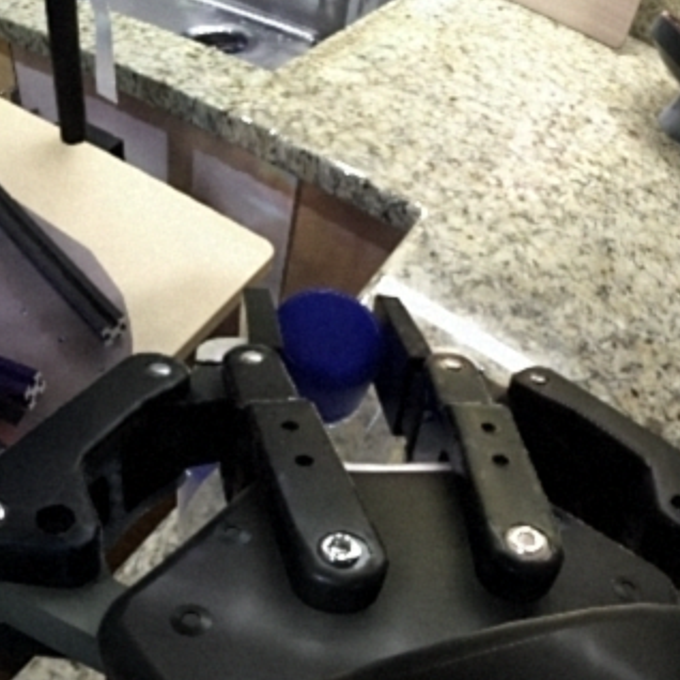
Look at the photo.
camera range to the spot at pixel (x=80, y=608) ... 7.3 centimetres
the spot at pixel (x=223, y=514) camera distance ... 8.8 centimetres
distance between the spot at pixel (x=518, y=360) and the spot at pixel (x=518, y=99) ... 35.4 centimetres
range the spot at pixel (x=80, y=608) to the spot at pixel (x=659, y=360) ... 47.0 centimetres
